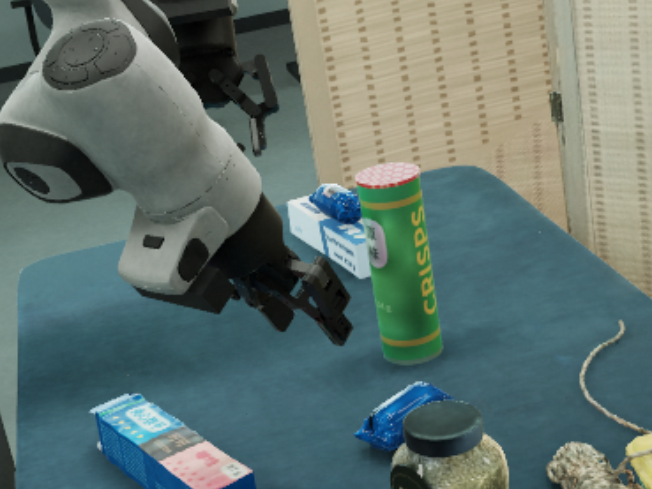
depth of the spot at pixel [341, 27]
Answer: 2.07 m
is the cookie box @ [168, 463] nearer to camera compared to the green chips can @ [407, 311]
Reply YES or NO.
Answer: YES
Say which is nearer to the lens: the clear jar @ [483, 475] or the spot at pixel [347, 228].
Answer: the clear jar @ [483, 475]
